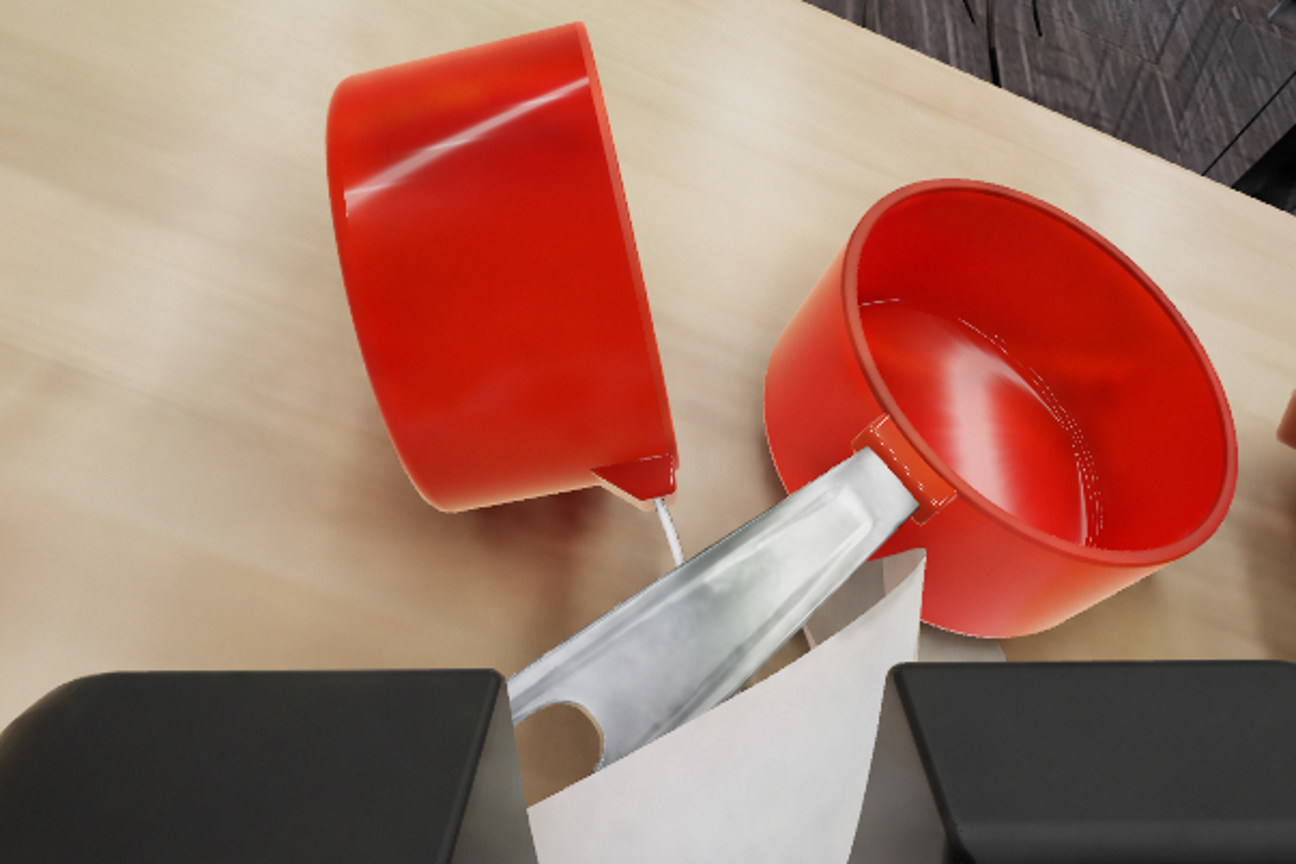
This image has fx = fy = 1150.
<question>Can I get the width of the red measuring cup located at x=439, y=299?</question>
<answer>0.034 metres</answer>
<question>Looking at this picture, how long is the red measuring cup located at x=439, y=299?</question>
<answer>0.057 metres</answer>
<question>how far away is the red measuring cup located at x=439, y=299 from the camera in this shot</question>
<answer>0.131 metres</answer>
